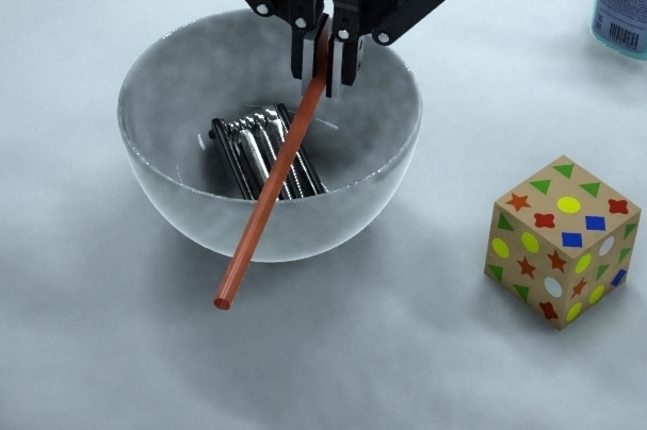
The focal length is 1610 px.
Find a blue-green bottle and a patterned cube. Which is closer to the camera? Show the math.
Blue-green bottle: pixel (639, 15), depth ~ 95.7 cm
Patterned cube: pixel (570, 261), depth ~ 78.3 cm
Comparison: 78.3 < 95.7
Answer: patterned cube
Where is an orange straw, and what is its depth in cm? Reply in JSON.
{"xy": [259, 225], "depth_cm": 70.1}
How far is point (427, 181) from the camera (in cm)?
89.1
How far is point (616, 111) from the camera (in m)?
0.945
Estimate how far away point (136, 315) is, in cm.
80.7
